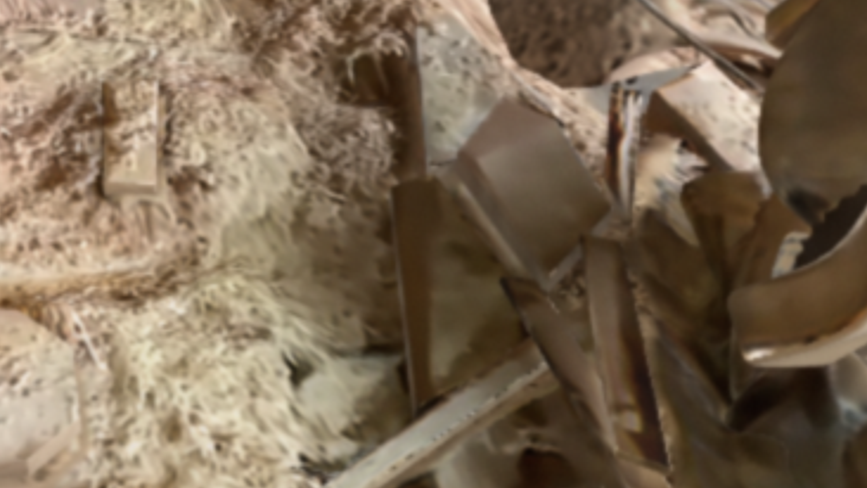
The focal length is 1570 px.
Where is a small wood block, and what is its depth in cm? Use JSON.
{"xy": [136, 98], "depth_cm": 118.5}
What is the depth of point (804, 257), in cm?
98.1
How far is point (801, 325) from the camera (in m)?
0.89
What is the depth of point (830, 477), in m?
0.99
